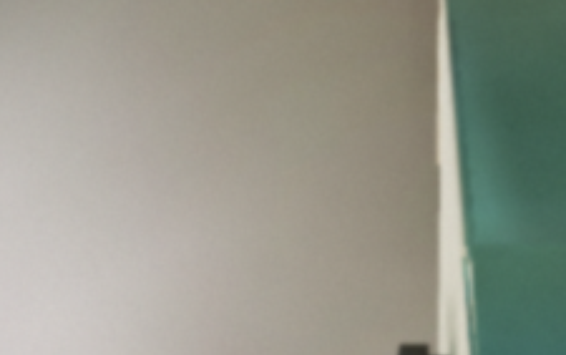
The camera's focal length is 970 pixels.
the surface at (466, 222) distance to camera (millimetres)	95
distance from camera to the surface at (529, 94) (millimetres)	121
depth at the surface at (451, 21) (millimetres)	151
